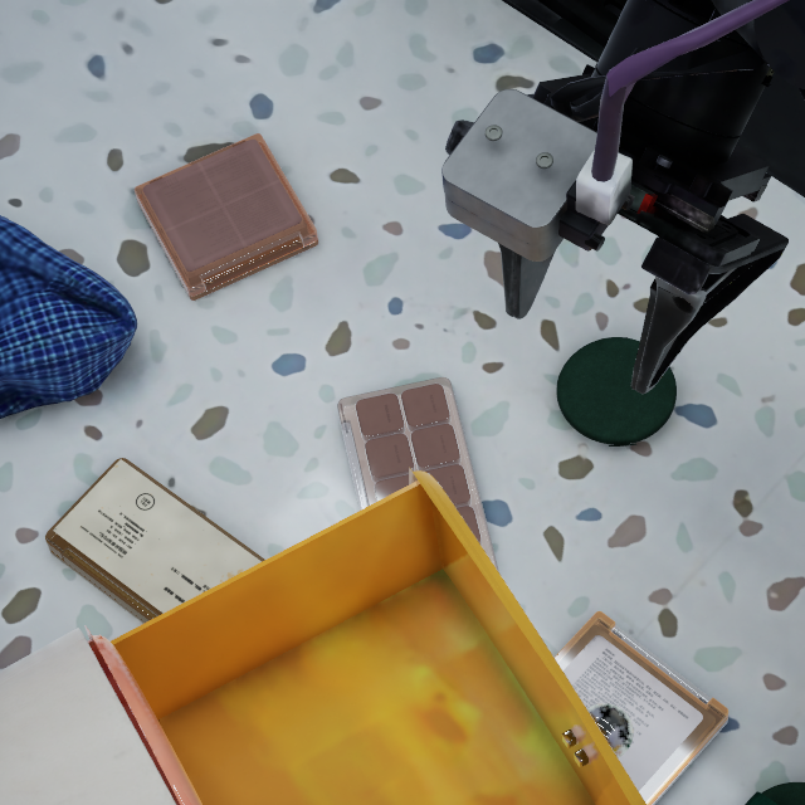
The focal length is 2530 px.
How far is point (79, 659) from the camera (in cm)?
83.2
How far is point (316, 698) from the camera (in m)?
0.965
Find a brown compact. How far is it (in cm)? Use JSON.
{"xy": [210, 247], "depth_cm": 117.6}
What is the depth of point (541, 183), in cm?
81.9
